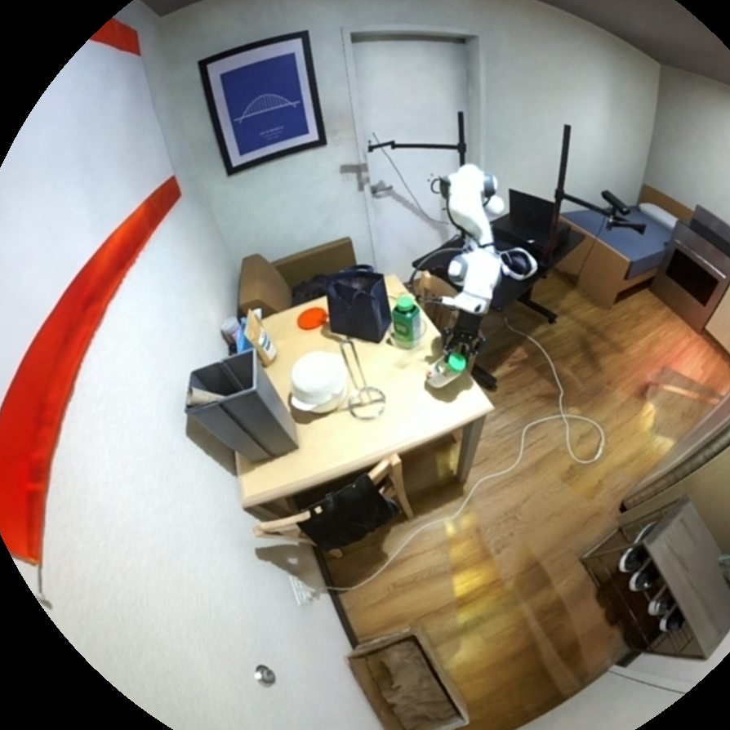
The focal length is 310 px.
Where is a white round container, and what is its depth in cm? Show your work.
Position in the image: (308, 375)
Edge pixels: (296, 399), (336, 358)
Span in pixels = sqrt((336 - 296)**2 + (399 - 358)**2) = 57 px
Real span ~ 19.2 cm
Distance = focal length * real span / span in pixels = 310 * 19.2 / 57 = 104.4 cm
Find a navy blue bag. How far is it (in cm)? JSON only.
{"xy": [367, 301], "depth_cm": 107.5}
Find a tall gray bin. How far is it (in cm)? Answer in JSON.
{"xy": [252, 407], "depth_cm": 71.2}
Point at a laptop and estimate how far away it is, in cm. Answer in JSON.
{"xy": [532, 211], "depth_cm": 164.4}
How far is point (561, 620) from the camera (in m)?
0.951
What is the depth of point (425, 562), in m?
1.277
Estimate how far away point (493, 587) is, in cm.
114.6
